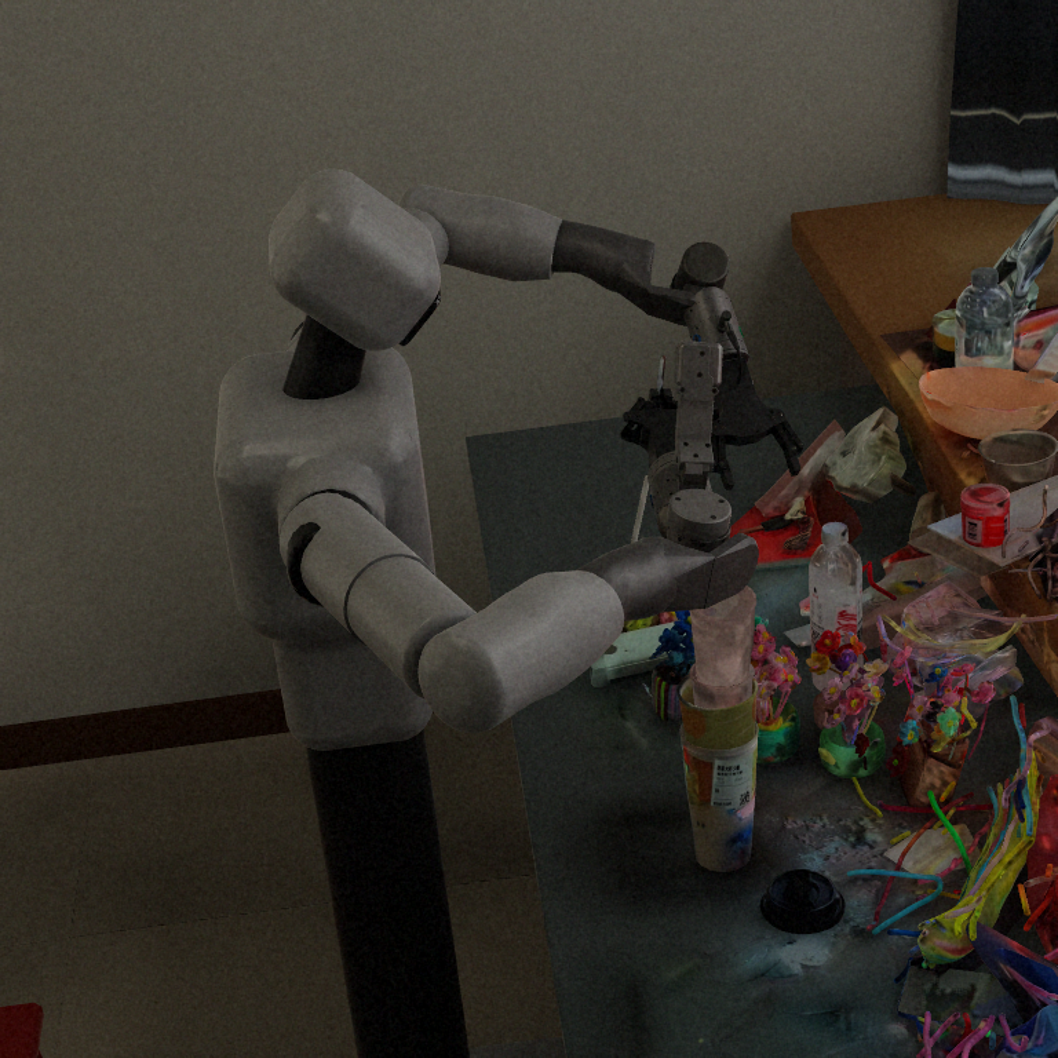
Edge to edge, the black lid located at (791, 897) spans 9 centimetres.
